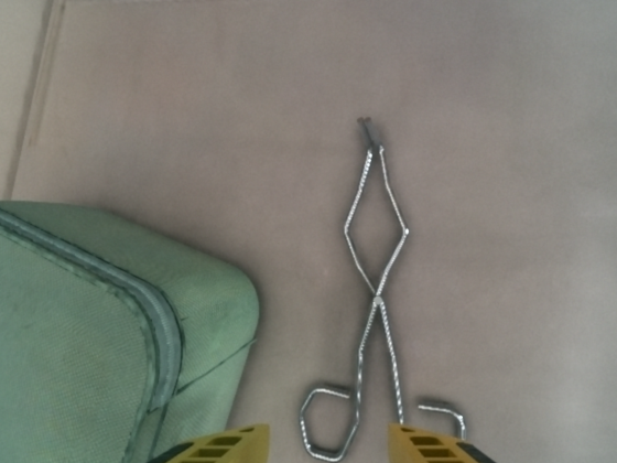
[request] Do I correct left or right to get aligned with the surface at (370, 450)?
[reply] right
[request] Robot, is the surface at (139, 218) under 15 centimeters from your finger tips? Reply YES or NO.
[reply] NO
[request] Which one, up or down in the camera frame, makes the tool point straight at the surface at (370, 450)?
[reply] down
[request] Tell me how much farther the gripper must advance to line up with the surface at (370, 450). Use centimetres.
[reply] 6.4
